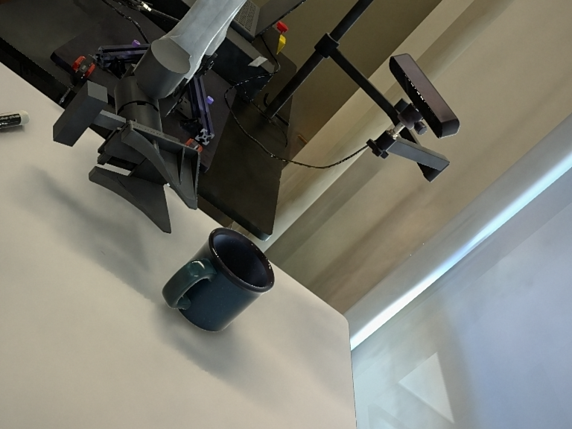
Input: Under 4 m from the camera, point (306, 39)?
Output: Yes.
Input: Under 3 m from the camera, point (136, 7)?
Output: Yes.
Input: Under 1 m from the camera, the marker at pixel (5, 119)?
Output: Yes.
